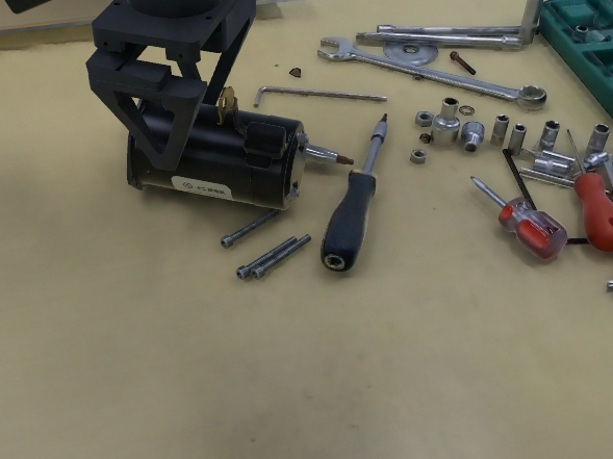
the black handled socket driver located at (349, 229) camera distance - 49.9cm
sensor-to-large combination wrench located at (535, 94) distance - 66.3cm
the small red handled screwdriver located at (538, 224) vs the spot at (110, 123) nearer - the small red handled screwdriver located at (538, 224)
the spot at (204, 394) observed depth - 43.2cm
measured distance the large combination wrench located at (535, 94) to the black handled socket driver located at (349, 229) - 26.2cm
